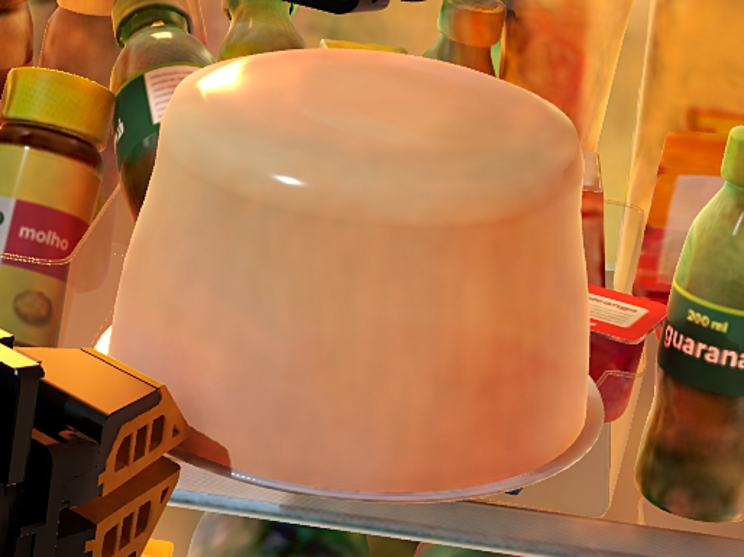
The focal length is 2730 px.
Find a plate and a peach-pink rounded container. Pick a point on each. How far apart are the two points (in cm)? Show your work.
Plate: pixel (597, 414), depth ≈ 90.6 cm
Peach-pink rounded container: pixel (436, 281), depth ≈ 82.4 cm
Offset across the image ≈ 7.2 cm
Depth offset = 90.6 - 82.4 = 8.2 cm
Distance = √(offset across the image² + depth offset²) = √(7.2² + 8.2²) = 10.9 cm
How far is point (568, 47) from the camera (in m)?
1.205
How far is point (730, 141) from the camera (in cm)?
102.1
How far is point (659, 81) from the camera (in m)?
1.212
